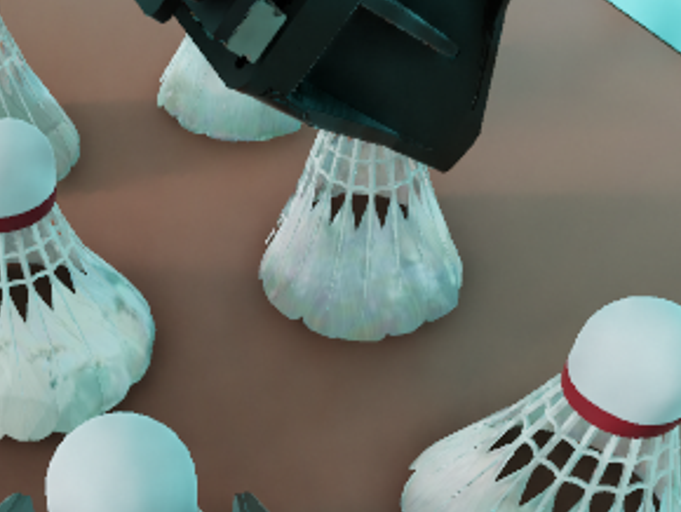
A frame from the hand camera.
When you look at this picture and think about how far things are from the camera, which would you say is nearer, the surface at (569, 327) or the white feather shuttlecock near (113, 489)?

The white feather shuttlecock near (113, 489) is in front.

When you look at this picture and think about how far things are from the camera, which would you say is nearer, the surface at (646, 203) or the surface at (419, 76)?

The surface at (419, 76) is in front.

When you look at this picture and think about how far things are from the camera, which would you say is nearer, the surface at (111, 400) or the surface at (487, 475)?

The surface at (487, 475) is in front.

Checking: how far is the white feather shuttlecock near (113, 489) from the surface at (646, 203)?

Roughly 9.0 inches in a straight line.

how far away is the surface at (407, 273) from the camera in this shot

Roughly 9.4 inches from the viewpoint.

